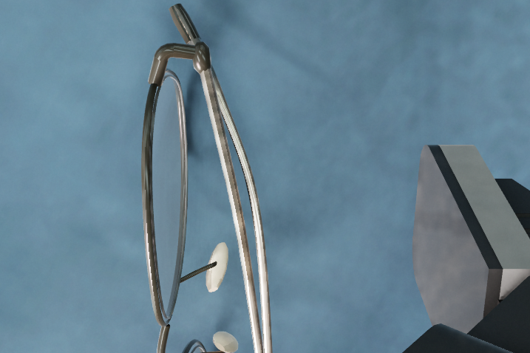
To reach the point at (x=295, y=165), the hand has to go right.
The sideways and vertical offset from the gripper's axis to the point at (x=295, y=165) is 3.5 cm to the right and 3.7 cm down.
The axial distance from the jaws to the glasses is 6.4 cm.
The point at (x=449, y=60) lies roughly 10.8 cm from the fingertips.
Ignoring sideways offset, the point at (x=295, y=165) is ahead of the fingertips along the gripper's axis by 8.3 cm.
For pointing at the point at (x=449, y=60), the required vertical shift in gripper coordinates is down.
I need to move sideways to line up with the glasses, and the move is 0.3 cm to the right.
